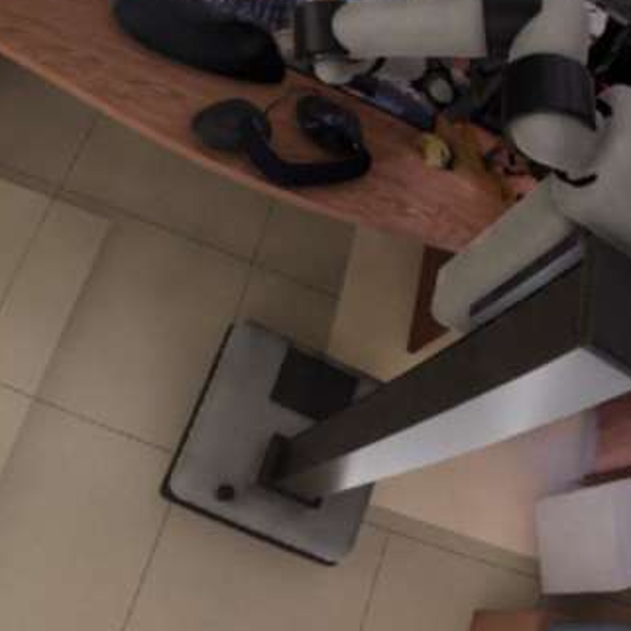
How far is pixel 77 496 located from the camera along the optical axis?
148.6 centimetres

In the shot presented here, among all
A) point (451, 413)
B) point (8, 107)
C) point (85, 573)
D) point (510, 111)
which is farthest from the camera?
point (8, 107)

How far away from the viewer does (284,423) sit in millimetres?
1545

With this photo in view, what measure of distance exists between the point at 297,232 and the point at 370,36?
1327mm

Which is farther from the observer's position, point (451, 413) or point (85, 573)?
point (85, 573)

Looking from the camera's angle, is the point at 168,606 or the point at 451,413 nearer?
the point at 451,413

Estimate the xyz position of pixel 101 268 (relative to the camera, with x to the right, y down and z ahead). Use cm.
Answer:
(-57.8, -13.0, 172.0)

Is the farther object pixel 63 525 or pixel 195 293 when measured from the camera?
pixel 195 293

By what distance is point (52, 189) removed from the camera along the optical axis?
68.84 inches

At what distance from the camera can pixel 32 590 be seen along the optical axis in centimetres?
136.2

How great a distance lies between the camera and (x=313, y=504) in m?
1.41

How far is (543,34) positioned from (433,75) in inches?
14.64

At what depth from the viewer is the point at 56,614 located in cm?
136.4

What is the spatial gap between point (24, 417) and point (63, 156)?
793 millimetres

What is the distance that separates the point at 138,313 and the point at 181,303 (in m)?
0.12

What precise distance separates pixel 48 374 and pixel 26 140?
28.85 inches

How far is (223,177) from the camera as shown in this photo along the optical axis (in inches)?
77.66

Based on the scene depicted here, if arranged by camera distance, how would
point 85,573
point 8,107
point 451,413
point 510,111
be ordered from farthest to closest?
point 8,107, point 85,573, point 451,413, point 510,111

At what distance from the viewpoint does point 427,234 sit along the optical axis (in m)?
1.10

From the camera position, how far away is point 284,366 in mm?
1590

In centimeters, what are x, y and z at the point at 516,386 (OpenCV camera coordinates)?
(22.1, 7.5, 70.2)

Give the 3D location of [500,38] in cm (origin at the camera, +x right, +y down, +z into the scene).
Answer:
(19.9, -27.2, 61.8)

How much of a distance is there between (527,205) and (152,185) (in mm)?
1366
